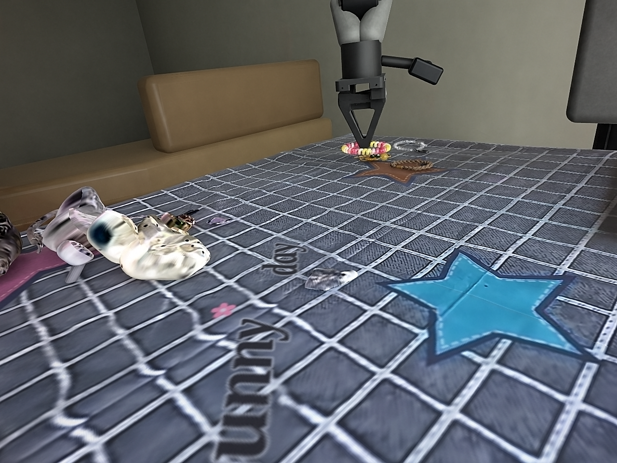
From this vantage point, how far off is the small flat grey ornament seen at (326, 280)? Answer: 0.292 m.
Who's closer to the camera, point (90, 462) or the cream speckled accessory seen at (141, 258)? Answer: Point (90, 462).
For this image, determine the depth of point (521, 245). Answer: 0.320 m.
